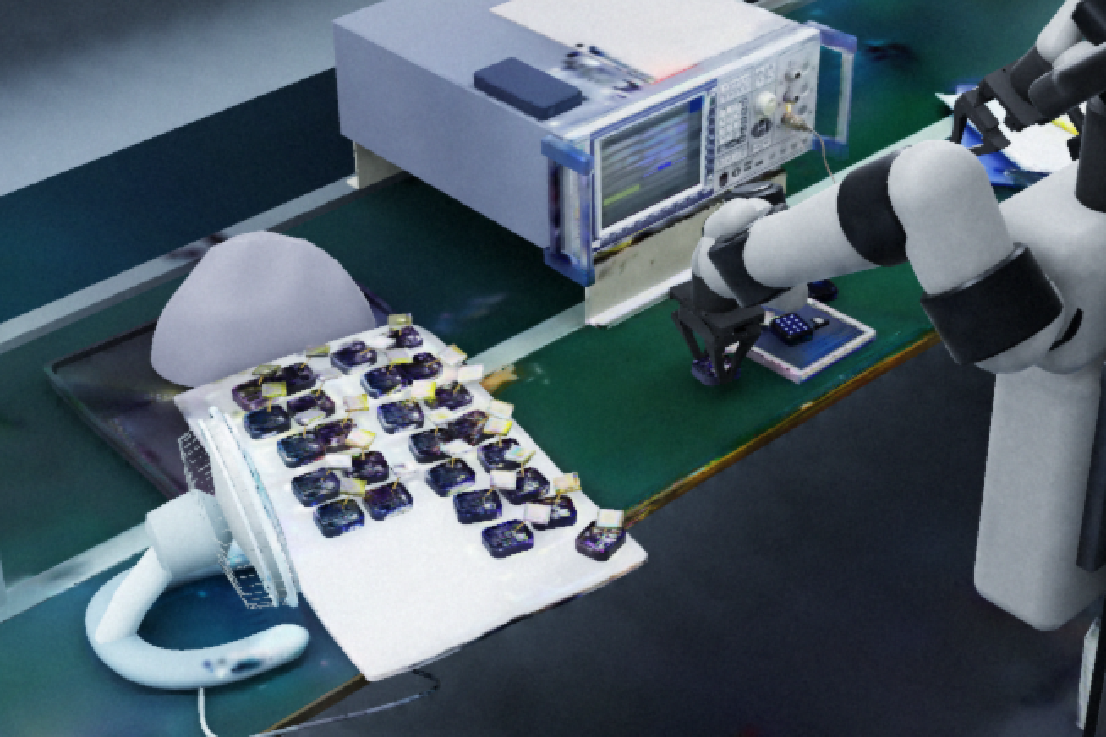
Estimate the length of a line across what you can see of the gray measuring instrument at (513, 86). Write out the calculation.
Real size ~ 58.0 cm
Opposite edges: (331, 21), (759, 175)
Size in pixels = sqrt((759 - 331)**2 + (175 - 21)**2) = 455 px
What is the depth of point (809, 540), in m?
3.17
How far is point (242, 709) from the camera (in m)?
1.88
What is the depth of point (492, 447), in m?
2.18
